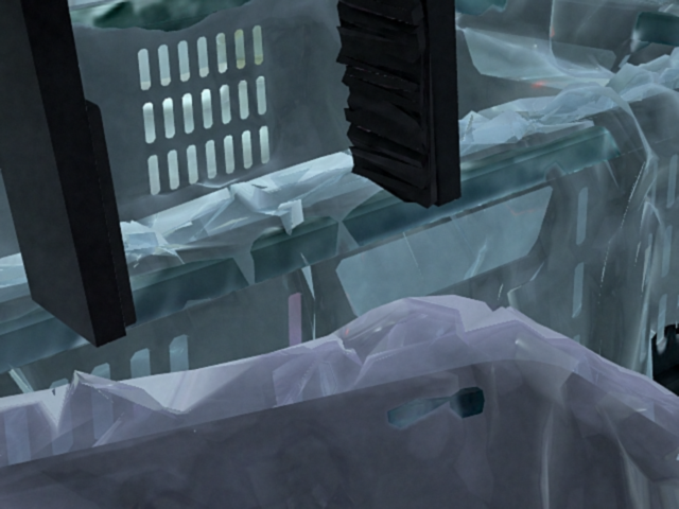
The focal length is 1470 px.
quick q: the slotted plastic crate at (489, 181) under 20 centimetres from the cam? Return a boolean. false
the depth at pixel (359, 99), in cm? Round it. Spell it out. thirty-three centimetres
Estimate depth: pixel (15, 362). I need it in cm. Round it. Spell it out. forty centimetres
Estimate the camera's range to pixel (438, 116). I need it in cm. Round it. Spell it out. thirty-two centimetres
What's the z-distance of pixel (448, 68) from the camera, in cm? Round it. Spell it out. thirty-one centimetres
